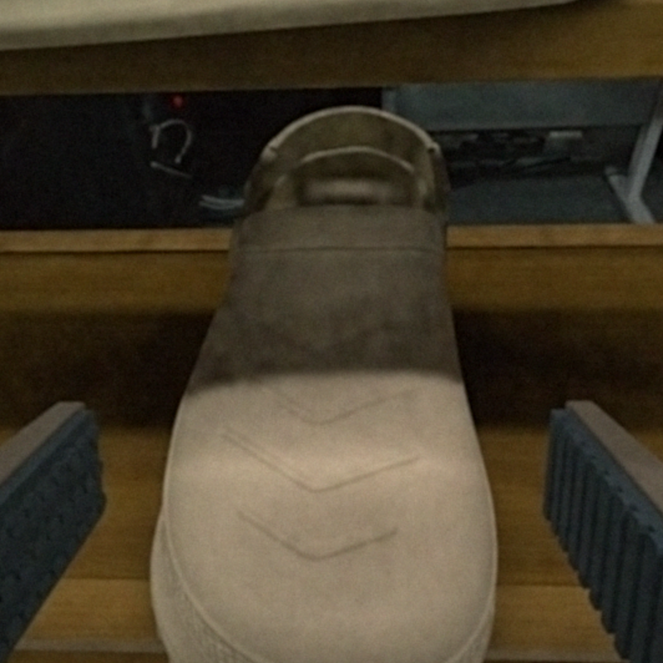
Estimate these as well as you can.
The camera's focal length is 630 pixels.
Input: does the beige clog @ (x=357, y=370) sit further than 300mm away from the lens
Output: No.
Input: what is distance of the surface at (x=13, y=585) to the camera
(Unit: millimeters)
Output: 77mm.
Input: Give the range difference of the surface at (x=170, y=155) relative to the surface at (x=165, y=587). (Unit: millimeters)
Output: 1633mm.
Input: What depth does the camera see the surface at (x=592, y=191) at? (Unit: millimeters)
Output: 1875mm.
